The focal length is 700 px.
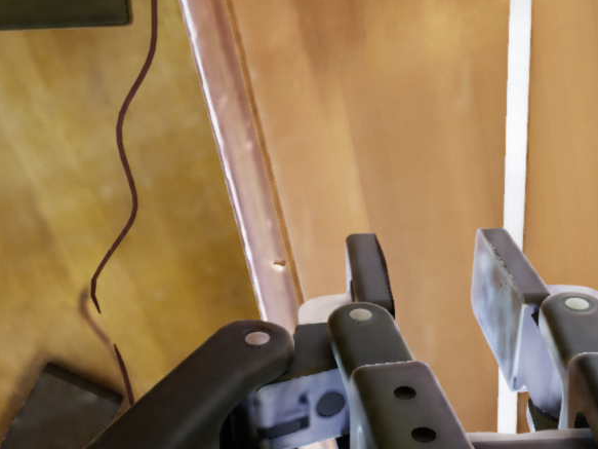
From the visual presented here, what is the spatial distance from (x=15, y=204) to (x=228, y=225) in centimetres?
22.4

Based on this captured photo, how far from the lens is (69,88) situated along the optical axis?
735mm

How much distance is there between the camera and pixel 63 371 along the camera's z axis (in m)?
0.782

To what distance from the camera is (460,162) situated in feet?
0.824

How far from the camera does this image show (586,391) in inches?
3.75

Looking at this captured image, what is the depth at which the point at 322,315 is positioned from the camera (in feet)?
0.440

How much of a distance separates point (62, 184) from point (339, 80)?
1.884 feet

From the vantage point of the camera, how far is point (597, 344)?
110mm

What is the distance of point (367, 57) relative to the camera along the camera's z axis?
24.2 cm

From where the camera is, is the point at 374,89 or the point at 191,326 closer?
the point at 374,89

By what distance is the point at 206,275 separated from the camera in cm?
78.3

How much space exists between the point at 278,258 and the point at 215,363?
0.145 metres

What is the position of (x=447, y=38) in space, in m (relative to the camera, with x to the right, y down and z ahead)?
(0.050, -0.062, 0.242)

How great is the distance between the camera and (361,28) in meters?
0.240

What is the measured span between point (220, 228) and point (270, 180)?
53.1 cm

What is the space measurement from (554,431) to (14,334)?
2.542 ft

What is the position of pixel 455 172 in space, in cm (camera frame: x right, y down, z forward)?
(5.6, -1.8, 25.2)

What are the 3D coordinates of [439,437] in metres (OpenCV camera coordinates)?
(0.017, 0.026, 0.085)

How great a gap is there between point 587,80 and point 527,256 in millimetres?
64

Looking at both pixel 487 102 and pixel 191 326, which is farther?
pixel 191 326
